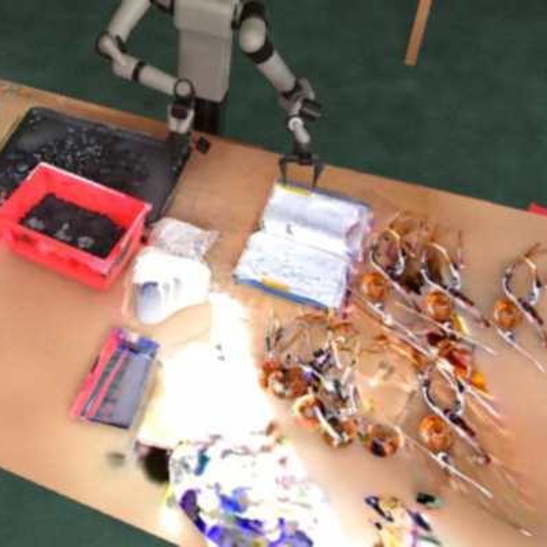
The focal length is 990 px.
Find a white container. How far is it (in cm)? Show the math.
Pixel: (178, 289)
Opposite edges: (131, 285), (208, 285)
Span in pixels = 208 - 131 = 77 px
Real span ≈ 23.1 cm
Distance from the camera = focal length * real span / span in pixels = 990 * 23.1 / 77 = 297.0 cm
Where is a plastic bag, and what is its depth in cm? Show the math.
Pixel: (249, 499)
Opposite edges: (172, 489), (307, 489)
Span in pixels = 307 - 172 = 135 px
Real span ≈ 34.2 cm
Distance from the camera = focal length * real span / span in pixels = 990 * 34.2 / 135 = 250.8 cm
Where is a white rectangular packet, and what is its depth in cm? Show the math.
Pixel: (279, 264)
Opposite edges: (258, 228), (355, 260)
Span in pixels = sqrt((355 - 258)^2 + (260 - 228)^2) = 102 px
Real span ≈ 32.0 cm
Distance from the camera = focal length * real span / span in pixels = 990 * 32.0 / 102 = 310.6 cm
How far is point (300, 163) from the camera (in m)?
2.994
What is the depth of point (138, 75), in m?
3.117
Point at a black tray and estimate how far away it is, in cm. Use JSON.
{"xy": [155, 196], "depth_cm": 321.7}
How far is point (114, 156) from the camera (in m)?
3.316
